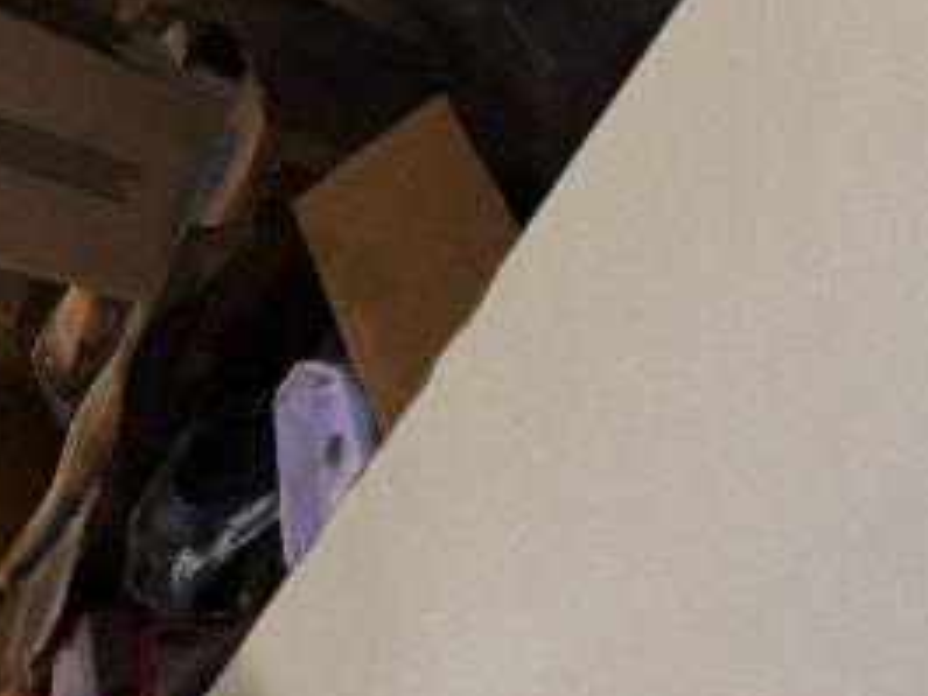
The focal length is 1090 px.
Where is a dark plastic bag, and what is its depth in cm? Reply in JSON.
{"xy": [243, 484], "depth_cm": 127.1}
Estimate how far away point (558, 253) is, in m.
0.490
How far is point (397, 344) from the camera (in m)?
0.953
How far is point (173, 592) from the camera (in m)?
1.270
